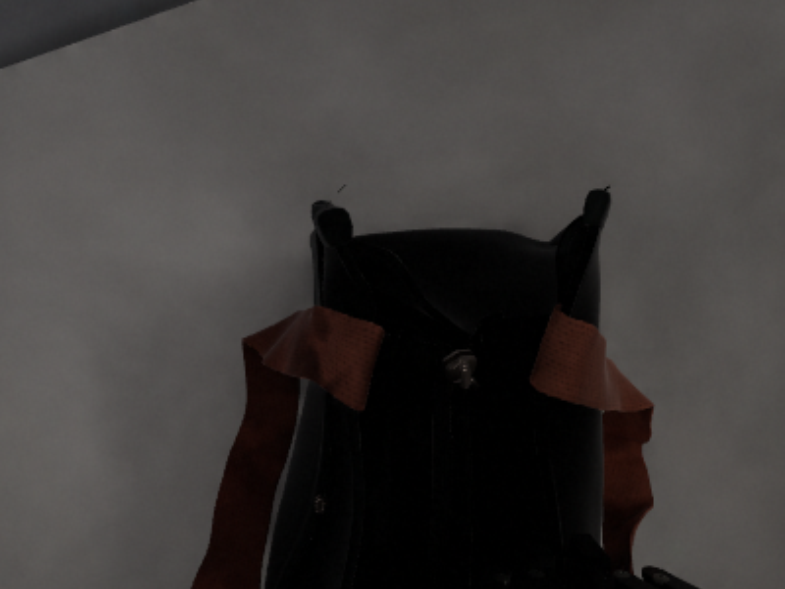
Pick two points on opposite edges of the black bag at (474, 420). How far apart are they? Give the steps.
Real size ≈ 20.0 cm
Opposite edges: (243, 420), (651, 420)
Size in the image = 651 − 243 = 408 px
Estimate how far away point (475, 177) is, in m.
0.377
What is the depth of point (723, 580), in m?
0.354
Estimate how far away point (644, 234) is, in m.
0.375
